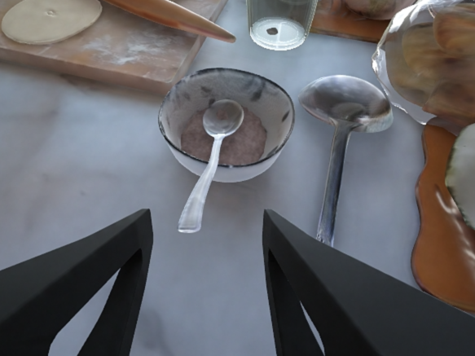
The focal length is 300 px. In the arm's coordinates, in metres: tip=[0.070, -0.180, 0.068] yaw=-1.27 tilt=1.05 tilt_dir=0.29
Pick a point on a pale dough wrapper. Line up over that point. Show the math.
Pale dough wrapper: at (68, 8)
Spot straight below the gripper: (215, 300)
Error right in the image ≈ -0.201 m
Error up in the image ≈ 0.358 m
Image right, in the arm's axes = (cos(yaw), sin(yaw)) = (cos(-1.27), sin(-1.27)) = (0.296, -0.955)
Image up, in the arm's axes = (-sin(yaw), cos(yaw)) = (0.955, 0.296)
Move = error right × image right + error up × image up = -0.201 × (0.296, -0.955) + 0.358 × (0.955, 0.296) = (0.282, 0.298) m
Target = tip + move = (0.070, -0.180) + (0.282, 0.298) = (0.352, 0.118) m
Length of the move = √(0.282² + 0.298²) = 0.410 m
Lined up already (within 0.02 m)? 0.410 ≥ 0.02, so no
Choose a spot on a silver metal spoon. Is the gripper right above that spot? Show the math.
Silver metal spoon: at (199, 191)
Spot straight below the gripper: (215, 300)
Error right in the image ≈ -0.009 m
Error up in the image ≈ 0.043 m
Image right, in the arm's axes = (cos(yaw), sin(yaw)) = (cos(-1.27), sin(-1.27)) = (0.296, -0.955)
Image up, in the arm's axes = (-sin(yaw), cos(yaw)) = (0.955, 0.296)
Move = error right × image right + error up × image up = -0.009 × (0.296, -0.955) + 0.043 × (0.955, 0.296) = (0.038, 0.021) m
Target = tip + move = (0.070, -0.180) + (0.038, 0.021) = (0.108, -0.159) m
Length of the move = √(0.038² + 0.021²) = 0.043 m
Lined up (within 0.02 m)? 0.043 ≥ 0.02, so no
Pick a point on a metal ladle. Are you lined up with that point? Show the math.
Metal ladle: at (329, 95)
Spot straight below the gripper: (215, 300)
Error right in the image ≈ 0.109 m
Error up in the image ≈ 0.178 m
Image right, in the arm's axes = (cos(yaw), sin(yaw)) = (cos(-1.27), sin(-1.27)) = (0.296, -0.955)
Image up, in the arm's axes = (-sin(yaw), cos(yaw)) = (0.955, 0.296)
Move = error right × image right + error up × image up = 0.109 × (0.296, -0.955) + 0.178 × (0.955, 0.296) = (0.202, -0.051) m
Target = tip + move = (0.070, -0.180) + (0.202, -0.051) = (0.272, -0.231) m
Length of the move = √(0.202² + (-0.051)²) = 0.208 m
Lined up (within 0.02 m)? 0.208 ≥ 0.02, so no
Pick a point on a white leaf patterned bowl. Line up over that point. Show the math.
White leaf patterned bowl: at (278, 125)
Spot straight below the gripper: (215, 300)
Error right in the image ≈ 0.057 m
Error up in the image ≈ 0.148 m
Image right, in the arm's axes = (cos(yaw), sin(yaw)) = (cos(-1.27), sin(-1.27)) = (0.296, -0.955)
Image up, in the arm's axes = (-sin(yaw), cos(yaw)) = (0.955, 0.296)
Move = error right × image right + error up × image up = 0.057 × (0.296, -0.955) + 0.148 × (0.955, 0.296) = (0.158, -0.011) m
Target = tip + move = (0.070, -0.180) + (0.158, -0.011) = (0.228, -0.191) m
Length of the move = √(0.158² + (-0.011)²) = 0.158 m
Lined up already (within 0.02 m)? 0.158 ≥ 0.02, so no
